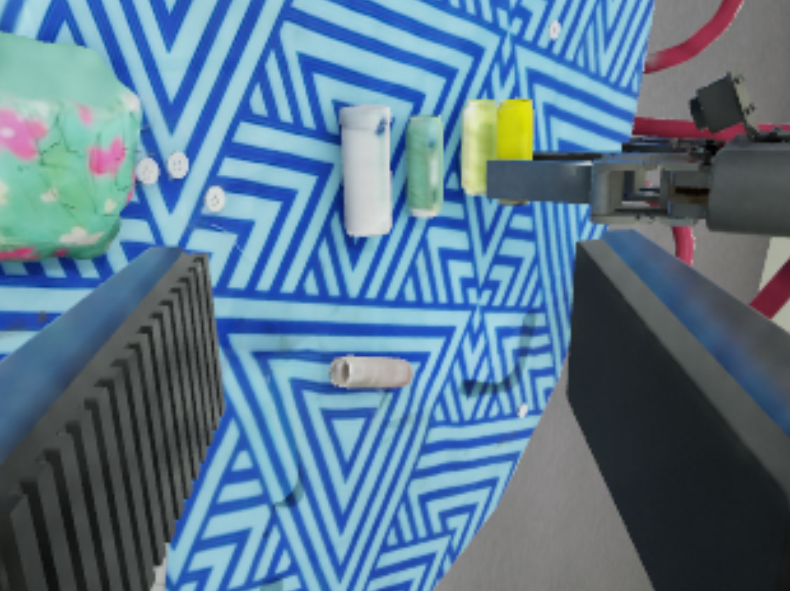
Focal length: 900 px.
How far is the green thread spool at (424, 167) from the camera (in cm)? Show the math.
Actual size ≈ 5.7 cm
Opposite edges: (424, 114), (424, 215)
Size in pixels = 215 − 114 = 101 px
Distance from the camera = focal length × actual size / size in pixels = 900 × 5.7 / 101 = 50.8 cm
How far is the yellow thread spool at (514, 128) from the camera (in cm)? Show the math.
Actual size ≈ 3.2 cm
Opposite edges: (514, 99), (514, 159)
Size in pixels = 159 − 99 = 60 px
Distance from the camera = focal length × actual size / size in pixels = 900 × 3.2 / 60 = 48.0 cm
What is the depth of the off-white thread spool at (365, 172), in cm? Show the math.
Actual size ≈ 6.8 cm
Opposite edges: (364, 104), (367, 236)
Size in pixels = √((367 − 364)² + (236 − 104)²) = 132 px
Distance from the camera = focal length × actual size / size in pixels = 900 × 6.8 / 132 = 46.4 cm
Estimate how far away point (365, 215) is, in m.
0.49
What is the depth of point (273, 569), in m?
0.55
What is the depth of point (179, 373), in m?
0.09
